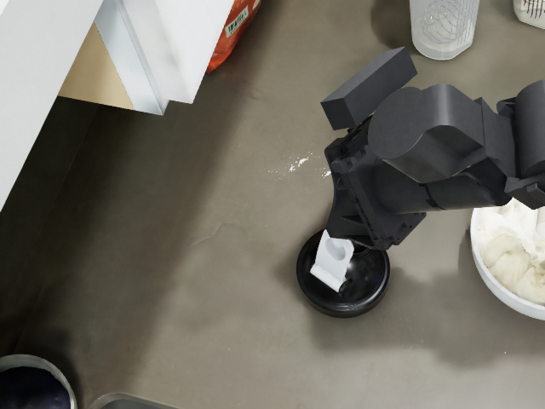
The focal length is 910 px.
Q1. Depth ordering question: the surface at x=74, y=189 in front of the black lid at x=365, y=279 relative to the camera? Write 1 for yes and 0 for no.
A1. 0

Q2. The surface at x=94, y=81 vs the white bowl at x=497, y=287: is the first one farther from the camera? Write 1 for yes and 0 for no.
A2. 0

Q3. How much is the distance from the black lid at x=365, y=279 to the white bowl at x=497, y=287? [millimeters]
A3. 130 mm

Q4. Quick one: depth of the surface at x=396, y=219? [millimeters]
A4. 770 mm

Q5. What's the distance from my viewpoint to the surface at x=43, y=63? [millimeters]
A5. 363 mm

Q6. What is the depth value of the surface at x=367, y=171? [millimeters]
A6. 750 mm

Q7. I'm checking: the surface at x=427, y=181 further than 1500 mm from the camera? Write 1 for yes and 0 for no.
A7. 0

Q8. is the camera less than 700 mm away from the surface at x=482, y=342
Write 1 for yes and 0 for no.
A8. 0

